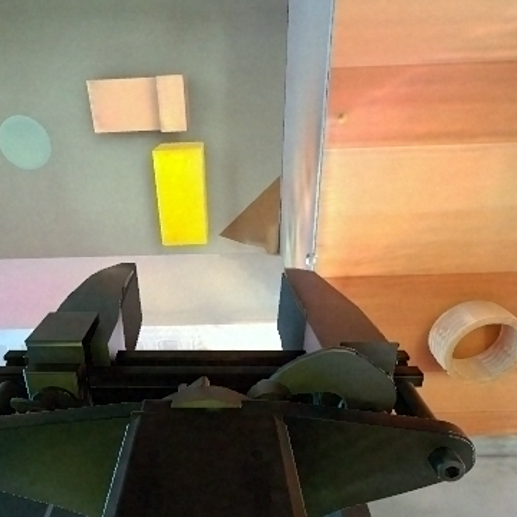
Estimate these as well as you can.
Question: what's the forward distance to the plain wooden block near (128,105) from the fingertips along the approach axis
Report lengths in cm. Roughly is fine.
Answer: 12

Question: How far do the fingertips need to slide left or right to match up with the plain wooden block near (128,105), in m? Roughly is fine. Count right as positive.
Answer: -0.05

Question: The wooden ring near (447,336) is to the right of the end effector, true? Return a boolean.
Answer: true

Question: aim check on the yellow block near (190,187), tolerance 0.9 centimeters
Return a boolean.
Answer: false

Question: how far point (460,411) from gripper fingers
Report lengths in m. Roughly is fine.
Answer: 0.18

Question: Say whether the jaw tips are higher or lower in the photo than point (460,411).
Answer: higher

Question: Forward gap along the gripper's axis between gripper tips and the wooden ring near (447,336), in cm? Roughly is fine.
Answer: 3

